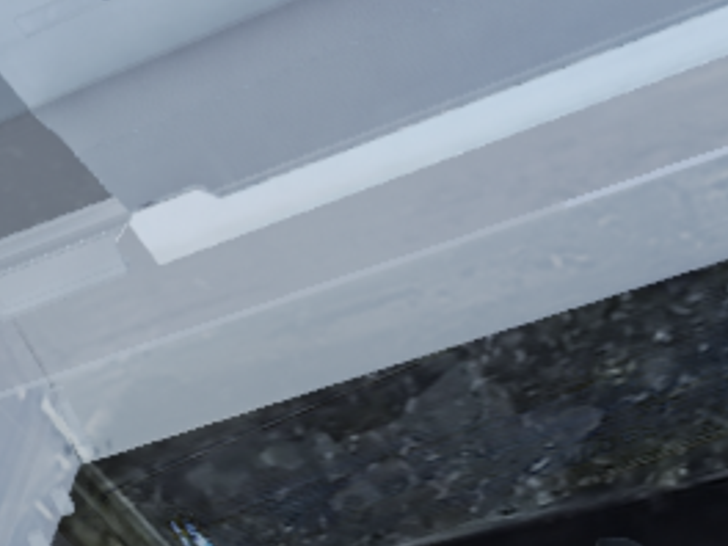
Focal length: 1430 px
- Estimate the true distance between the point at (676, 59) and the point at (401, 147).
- 7.3 centimetres
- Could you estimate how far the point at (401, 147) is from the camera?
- 37.2 centimetres
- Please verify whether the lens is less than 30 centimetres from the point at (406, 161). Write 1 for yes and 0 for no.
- 0
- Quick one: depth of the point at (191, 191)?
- 38.0 centimetres
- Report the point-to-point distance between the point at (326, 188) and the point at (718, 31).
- 10.8 centimetres
